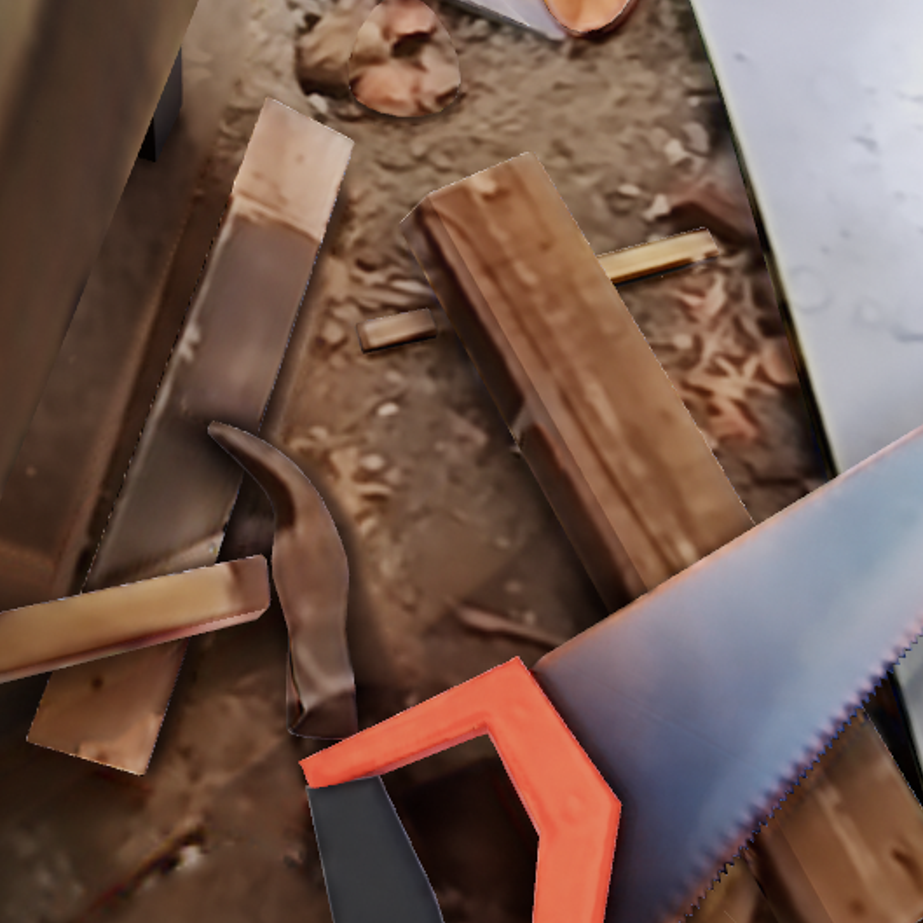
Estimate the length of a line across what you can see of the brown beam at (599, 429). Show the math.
Physical size ≈ 19.8 cm
Edge pixels: (454, 183), (683, 570)
Apparent size = √((683 − 454)² + (570 − 183)²) = 450 px
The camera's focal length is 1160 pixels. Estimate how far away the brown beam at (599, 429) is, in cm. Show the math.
Distance = focal length × physical size ÷ apparent size = 1160 × 19.8 ÷ 450 = 51.0 cm
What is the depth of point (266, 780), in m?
0.485
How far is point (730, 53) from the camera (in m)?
0.616
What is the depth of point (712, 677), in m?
0.464
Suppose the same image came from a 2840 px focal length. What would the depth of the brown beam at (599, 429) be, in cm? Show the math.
Distance = focal length × physical size ÷ apparent size = 2840 × 19.8 ÷ 450 = 125.0 cm
